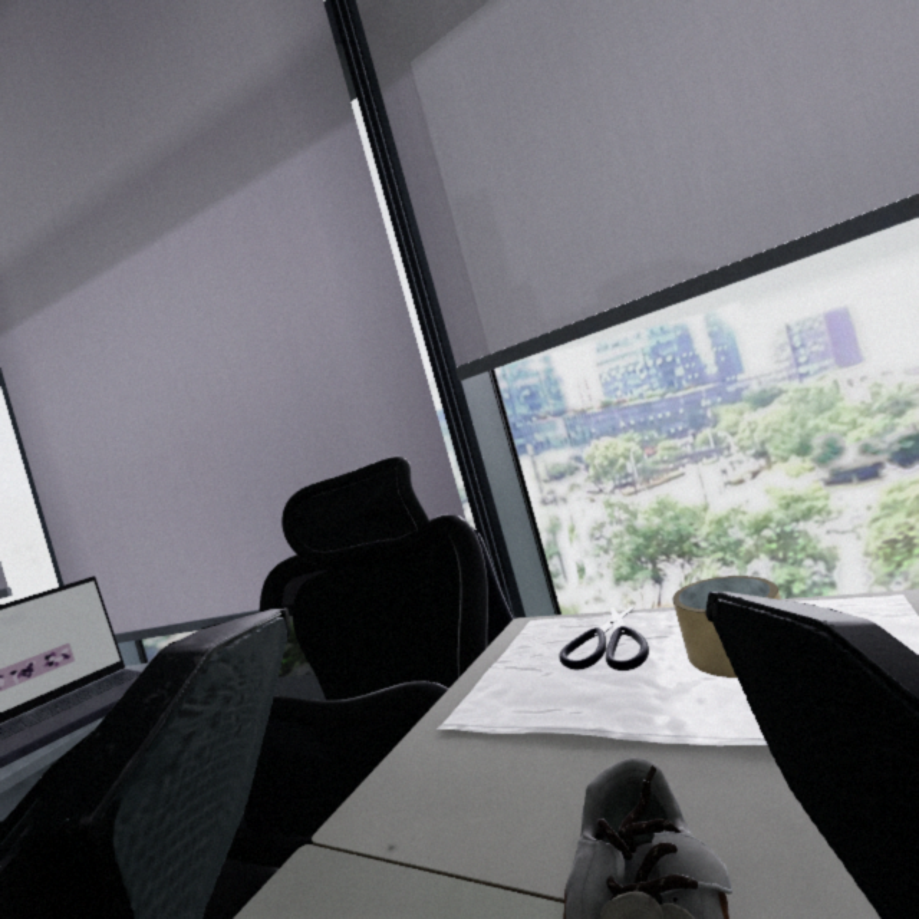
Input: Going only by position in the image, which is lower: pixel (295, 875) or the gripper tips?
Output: Pixel (295, 875).
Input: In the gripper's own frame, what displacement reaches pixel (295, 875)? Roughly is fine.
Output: Left 0.12m, down 0.32m and forward 0.17m.
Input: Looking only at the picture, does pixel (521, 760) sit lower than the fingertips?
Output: Yes.
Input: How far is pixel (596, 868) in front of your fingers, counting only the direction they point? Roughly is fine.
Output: 0.07m.
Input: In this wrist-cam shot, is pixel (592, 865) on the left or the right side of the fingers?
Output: Right.
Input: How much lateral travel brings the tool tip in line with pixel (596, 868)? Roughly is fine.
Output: Right 0.05m.
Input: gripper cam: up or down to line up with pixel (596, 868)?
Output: Down.
